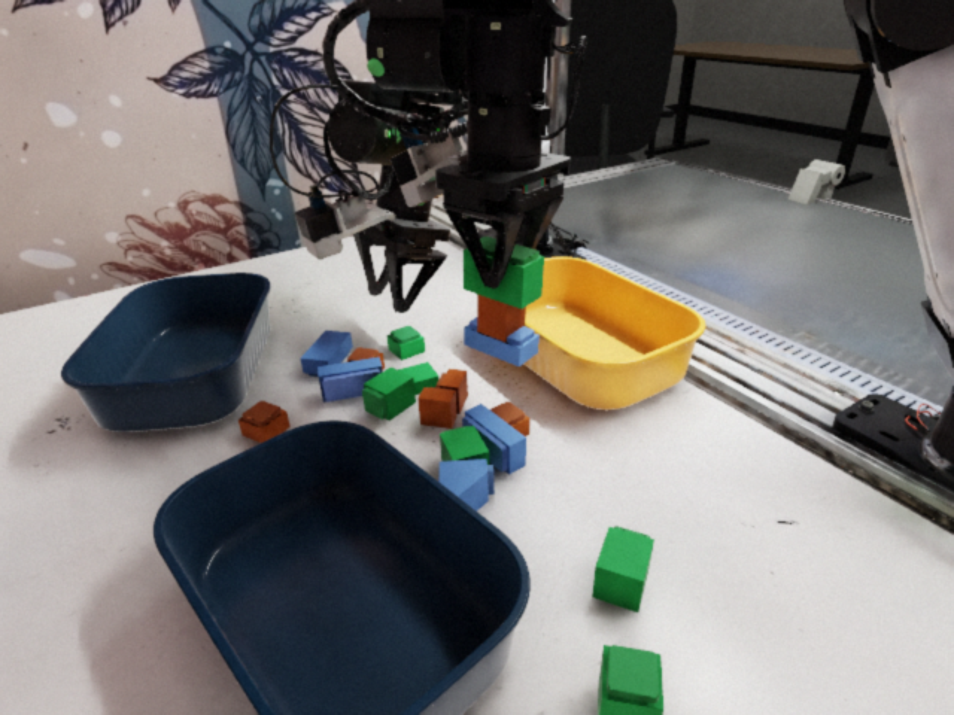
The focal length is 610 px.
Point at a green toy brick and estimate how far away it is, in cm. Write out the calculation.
Location: (528, 267)
Endpoints: (518, 287), (533, 248)
Span in pixels = sqrt((533 - 518)**2 + (287 - 248)**2) = 42 px
True span ~ 3.6 cm
Depth = focal length * true span / span in pixels = 610 * 3.6 / 42 = 52.3 cm
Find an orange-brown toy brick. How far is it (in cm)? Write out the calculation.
Location: (270, 419)
Endpoints: (241, 431), (284, 410)
Span in pixels = sqrt((284 - 241)**2 + (431 - 410)**2) = 48 px
True span ~ 4.4 cm
Depth = focal length * true span / span in pixels = 610 * 4.4 / 48 = 55.9 cm
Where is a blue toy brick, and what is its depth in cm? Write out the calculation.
Location: (510, 459)
Endpoints: (465, 416), (526, 464)
Span in pixels = sqrt((526 - 465)**2 + (464 - 416)**2) = 78 px
True span ~ 6.8 cm
Depth = focal length * true span / span in pixels = 610 * 6.8 / 78 = 53.2 cm
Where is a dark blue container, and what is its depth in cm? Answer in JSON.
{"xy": [127, 386], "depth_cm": 54.6}
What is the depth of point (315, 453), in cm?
49.6
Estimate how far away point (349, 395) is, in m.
0.628
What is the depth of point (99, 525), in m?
0.492
